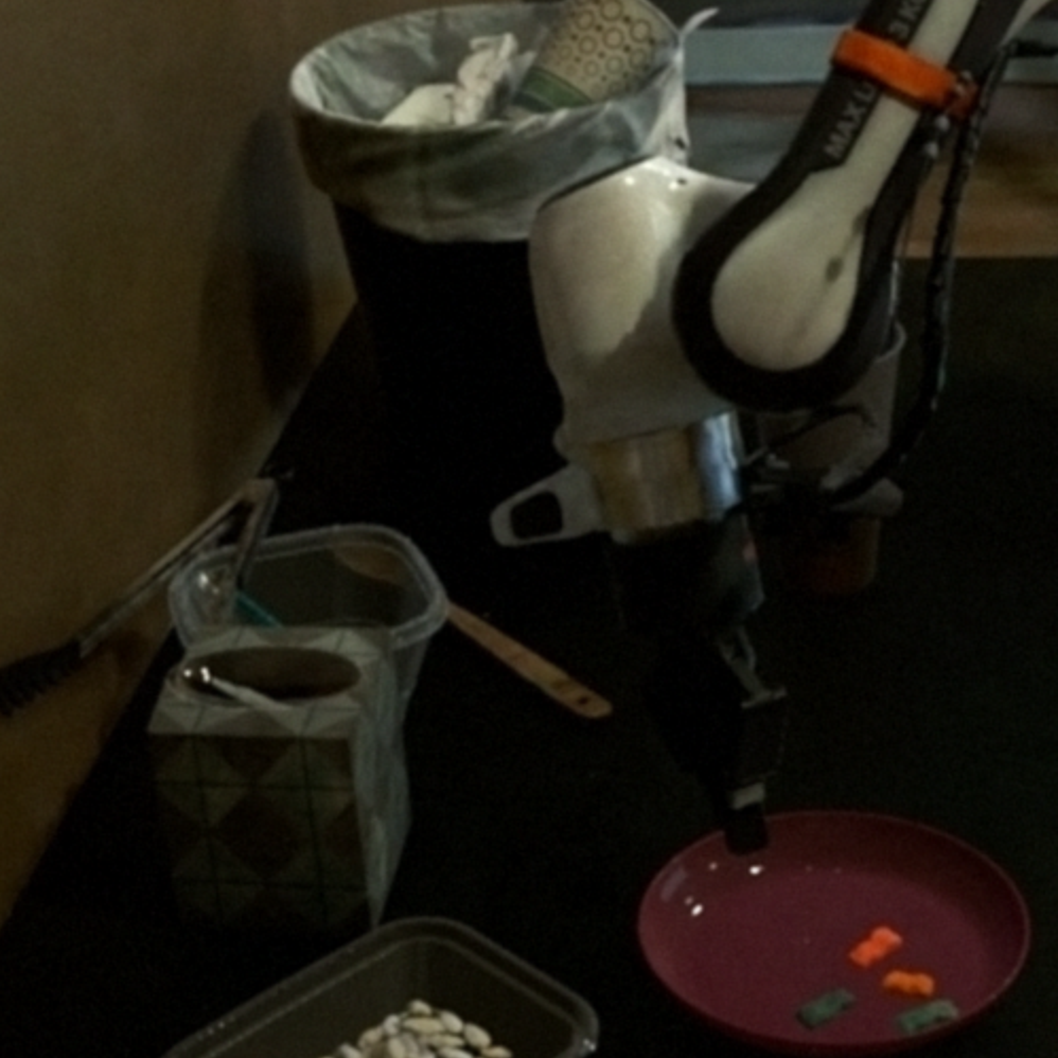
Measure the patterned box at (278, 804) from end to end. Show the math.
Physical size ≈ 16.8 cm
Opposite edges: (278, 628), (278, 932)
Size in pixels = 932 − 628 = 304 px
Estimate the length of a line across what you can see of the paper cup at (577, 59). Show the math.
Physical size ≈ 6.8 cm
Opposite edges: (543, 42), (632, 88)
Size in pixels = √((632 − 543)² + (88 − 42)²) = 100 px
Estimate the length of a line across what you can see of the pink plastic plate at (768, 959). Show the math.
Physical size ≈ 18.9 cm
Opposite edges: (638, 936), (1027, 936)
Size in pixels = 1027 − 638 = 389 px
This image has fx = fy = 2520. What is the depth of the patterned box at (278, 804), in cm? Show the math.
Distance = focal length × physical size ÷ size in pixels = 2520 × 16.8 ÷ 304 = 139.3 cm
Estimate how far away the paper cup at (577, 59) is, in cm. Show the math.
Distance = focal length × physical size ÷ size in pixels = 2520 × 6.8 ÷ 100 = 171.4 cm
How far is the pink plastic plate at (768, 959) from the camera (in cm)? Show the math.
Distance = focal length × physical size ÷ size in pixels = 2520 × 18.9 ÷ 389 = 122.4 cm
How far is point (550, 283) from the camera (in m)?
1.26
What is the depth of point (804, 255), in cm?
113.9
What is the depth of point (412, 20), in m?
1.90
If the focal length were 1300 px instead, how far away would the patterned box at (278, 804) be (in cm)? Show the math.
Distance = focal length × physical size ÷ size in pixels = 1300 × 16.8 ÷ 304 = 71.8 cm
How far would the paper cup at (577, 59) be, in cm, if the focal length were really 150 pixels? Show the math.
Distance = focal length × physical size ÷ size in pixels = 150 × 6.8 ÷ 100 = 10.2 cm
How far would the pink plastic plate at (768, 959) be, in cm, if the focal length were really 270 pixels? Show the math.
Distance = focal length × physical size ÷ size in pixels = 270 × 18.9 ÷ 389 = 13.1 cm
